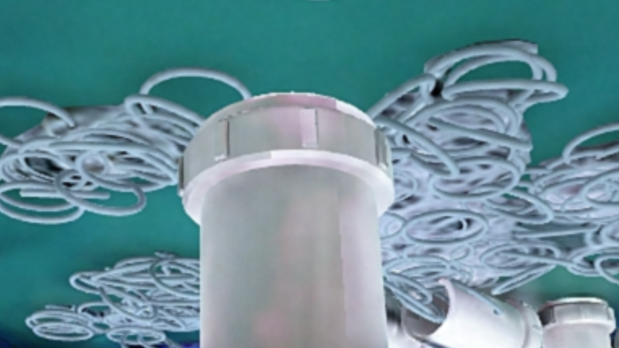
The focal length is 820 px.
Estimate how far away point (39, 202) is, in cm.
23.7
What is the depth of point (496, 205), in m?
0.229
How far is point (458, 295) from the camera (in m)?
0.280
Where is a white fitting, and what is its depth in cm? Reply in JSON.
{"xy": [280, 347], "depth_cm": 9.6}
